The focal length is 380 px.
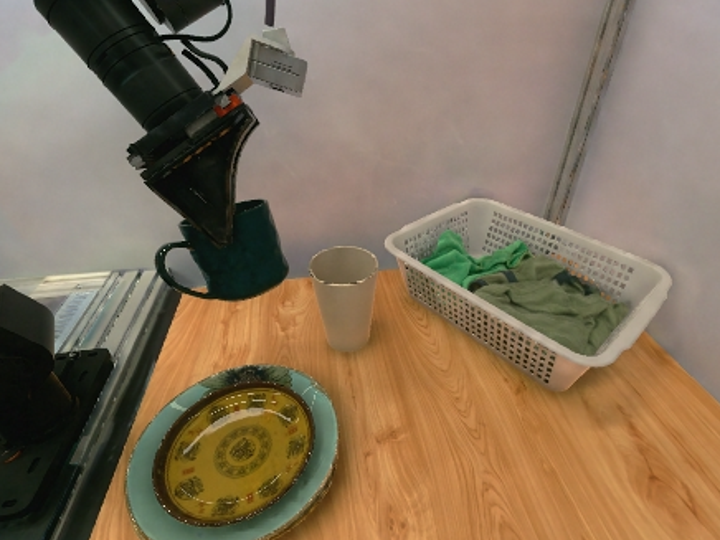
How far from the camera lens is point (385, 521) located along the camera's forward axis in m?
0.359

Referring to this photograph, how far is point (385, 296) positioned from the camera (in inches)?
24.98

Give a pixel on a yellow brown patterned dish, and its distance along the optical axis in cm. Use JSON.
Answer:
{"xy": [198, 466], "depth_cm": 39.0}

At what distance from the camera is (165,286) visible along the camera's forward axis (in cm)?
71.0

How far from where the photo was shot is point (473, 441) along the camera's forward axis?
418 mm

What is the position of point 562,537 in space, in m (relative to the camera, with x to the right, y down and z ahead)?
(0.190, 0.251, 0.335)

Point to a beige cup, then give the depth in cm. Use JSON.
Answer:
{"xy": [352, 298], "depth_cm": 46.6}

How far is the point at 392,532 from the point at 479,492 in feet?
0.314

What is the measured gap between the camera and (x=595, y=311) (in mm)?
508

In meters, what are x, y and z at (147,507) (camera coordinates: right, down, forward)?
(-0.186, 0.212, 0.358)

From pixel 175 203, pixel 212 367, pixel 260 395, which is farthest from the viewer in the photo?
pixel 212 367

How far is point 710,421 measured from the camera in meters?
0.418

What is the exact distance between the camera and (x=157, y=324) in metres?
0.617

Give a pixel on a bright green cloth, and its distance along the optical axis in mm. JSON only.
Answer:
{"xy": [448, 261], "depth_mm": 611}

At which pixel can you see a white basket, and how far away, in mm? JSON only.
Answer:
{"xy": [649, 299], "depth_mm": 447}

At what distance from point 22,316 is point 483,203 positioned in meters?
0.641

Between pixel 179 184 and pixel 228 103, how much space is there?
0.280ft

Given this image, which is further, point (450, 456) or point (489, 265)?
point (489, 265)

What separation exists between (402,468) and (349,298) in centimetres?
19.6

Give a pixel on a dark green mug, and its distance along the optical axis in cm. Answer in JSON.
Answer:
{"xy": [260, 245], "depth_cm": 38.7}

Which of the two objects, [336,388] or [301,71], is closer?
[301,71]

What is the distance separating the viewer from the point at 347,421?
0.448 meters
